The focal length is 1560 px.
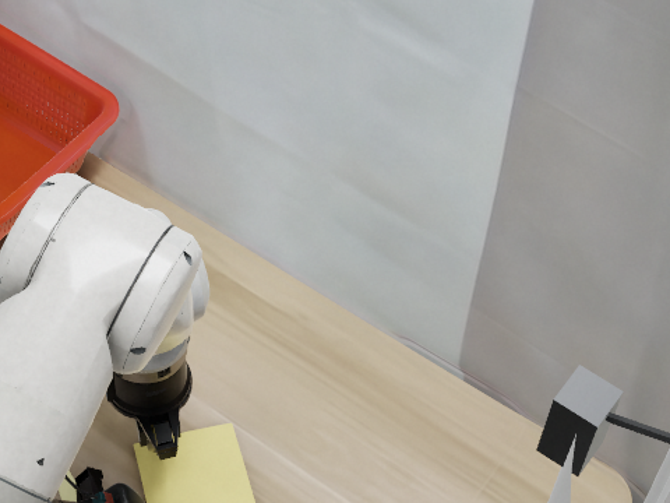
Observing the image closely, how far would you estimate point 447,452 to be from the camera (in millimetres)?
1552

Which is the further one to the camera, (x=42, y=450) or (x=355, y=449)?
(x=355, y=449)

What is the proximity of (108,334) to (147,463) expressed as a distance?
0.579 meters

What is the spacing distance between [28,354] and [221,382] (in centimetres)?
65.9

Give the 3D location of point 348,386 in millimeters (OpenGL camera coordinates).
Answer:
(14, -137, -1589)

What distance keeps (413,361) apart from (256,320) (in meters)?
0.170

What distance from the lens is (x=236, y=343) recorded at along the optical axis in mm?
1612

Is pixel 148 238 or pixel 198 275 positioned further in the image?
pixel 198 275

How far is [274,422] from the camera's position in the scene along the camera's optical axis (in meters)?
1.560

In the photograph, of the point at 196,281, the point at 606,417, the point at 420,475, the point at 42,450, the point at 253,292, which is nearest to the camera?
the point at 606,417

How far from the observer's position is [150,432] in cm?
141.2

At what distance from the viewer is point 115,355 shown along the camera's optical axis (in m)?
0.972

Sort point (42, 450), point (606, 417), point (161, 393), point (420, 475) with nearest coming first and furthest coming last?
point (606, 417)
point (42, 450)
point (161, 393)
point (420, 475)

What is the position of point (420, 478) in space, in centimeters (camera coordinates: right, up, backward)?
(8.4, -22.3, -153.3)

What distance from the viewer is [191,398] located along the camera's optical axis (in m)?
1.571

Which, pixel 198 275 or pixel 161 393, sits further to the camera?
pixel 161 393

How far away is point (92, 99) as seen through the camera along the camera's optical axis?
166.7cm

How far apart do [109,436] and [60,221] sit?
24.17 inches

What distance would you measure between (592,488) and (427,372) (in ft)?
0.668

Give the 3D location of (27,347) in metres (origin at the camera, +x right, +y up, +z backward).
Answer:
(-0.185, -0.057, -0.933)

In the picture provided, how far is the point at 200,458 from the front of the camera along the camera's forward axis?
60.10 inches

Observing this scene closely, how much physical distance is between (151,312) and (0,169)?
32.12 inches

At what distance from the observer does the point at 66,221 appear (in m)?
0.961
